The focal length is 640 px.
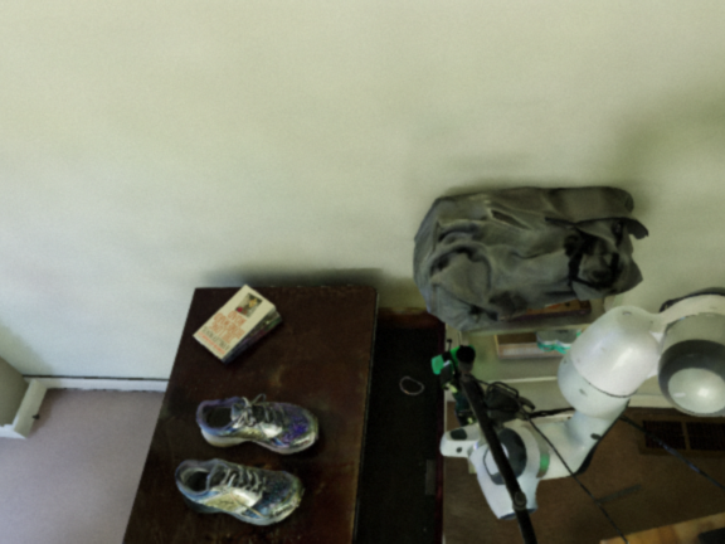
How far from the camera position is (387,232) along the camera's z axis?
1.52m

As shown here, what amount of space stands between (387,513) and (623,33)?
1.03 meters

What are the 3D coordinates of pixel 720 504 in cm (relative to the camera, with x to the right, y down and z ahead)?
(104.1, 67.6, 192.7)

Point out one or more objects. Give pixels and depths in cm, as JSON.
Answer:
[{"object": "cream book", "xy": [232, 329], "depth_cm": 153.4}, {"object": "dark grey jacket", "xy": [482, 277], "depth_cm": 124.5}, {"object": "sneaker", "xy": [251, 422], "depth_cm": 132.4}, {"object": "paperback", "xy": [275, 316], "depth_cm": 155.6}]

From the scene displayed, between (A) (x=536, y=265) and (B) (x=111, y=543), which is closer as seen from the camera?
(A) (x=536, y=265)

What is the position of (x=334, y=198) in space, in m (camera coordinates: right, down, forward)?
(-0.064, -0.165, 1.440)

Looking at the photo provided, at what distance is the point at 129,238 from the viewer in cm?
163.9

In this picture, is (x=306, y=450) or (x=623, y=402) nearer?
(x=623, y=402)

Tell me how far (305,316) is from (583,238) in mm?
675

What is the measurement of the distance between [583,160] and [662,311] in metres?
0.41

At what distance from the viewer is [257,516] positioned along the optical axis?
4.189 ft

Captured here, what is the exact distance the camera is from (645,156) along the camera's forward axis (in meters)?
1.26

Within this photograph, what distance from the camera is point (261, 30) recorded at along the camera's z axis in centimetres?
110.0

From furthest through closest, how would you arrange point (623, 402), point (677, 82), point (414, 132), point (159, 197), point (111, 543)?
point (111, 543) → point (159, 197) → point (414, 132) → point (677, 82) → point (623, 402)

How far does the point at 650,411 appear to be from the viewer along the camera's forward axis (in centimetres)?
211.4

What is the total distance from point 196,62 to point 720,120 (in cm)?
94.6

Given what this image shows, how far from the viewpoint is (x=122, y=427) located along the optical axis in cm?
236.0

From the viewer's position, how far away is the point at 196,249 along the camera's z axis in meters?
1.65
